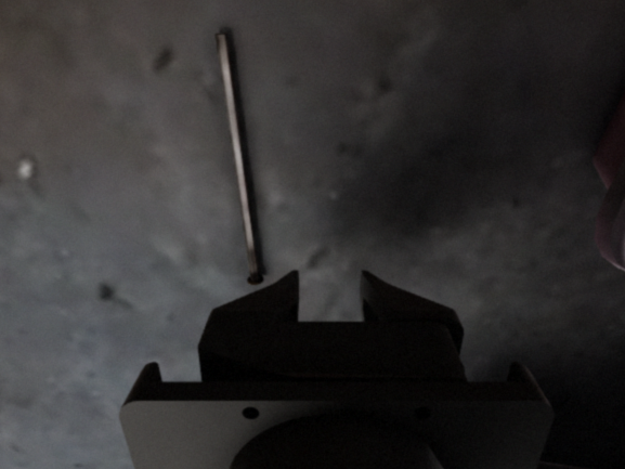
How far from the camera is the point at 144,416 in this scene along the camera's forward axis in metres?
0.099

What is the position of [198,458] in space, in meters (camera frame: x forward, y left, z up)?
(0.106, 0.028, -0.056)

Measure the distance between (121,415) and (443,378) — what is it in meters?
0.076

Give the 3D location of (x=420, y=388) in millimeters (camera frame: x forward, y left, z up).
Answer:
(99, -26, -36)

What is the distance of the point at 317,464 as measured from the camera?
0.285 ft

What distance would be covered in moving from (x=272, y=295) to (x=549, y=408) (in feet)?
0.285

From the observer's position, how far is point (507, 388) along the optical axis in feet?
0.323

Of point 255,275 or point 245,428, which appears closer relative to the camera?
point 245,428

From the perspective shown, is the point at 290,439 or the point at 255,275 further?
the point at 255,275

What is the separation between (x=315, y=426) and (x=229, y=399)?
2.1 centimetres

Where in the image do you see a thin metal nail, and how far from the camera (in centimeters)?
[251,260], 21.7 centimeters

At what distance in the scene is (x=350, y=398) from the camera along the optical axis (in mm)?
97

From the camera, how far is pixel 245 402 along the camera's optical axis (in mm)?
97

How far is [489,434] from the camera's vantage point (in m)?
0.100

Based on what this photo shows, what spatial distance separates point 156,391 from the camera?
9.9 centimetres

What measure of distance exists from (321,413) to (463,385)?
34 mm

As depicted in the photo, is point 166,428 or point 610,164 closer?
point 166,428

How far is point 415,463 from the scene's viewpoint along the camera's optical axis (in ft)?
0.303
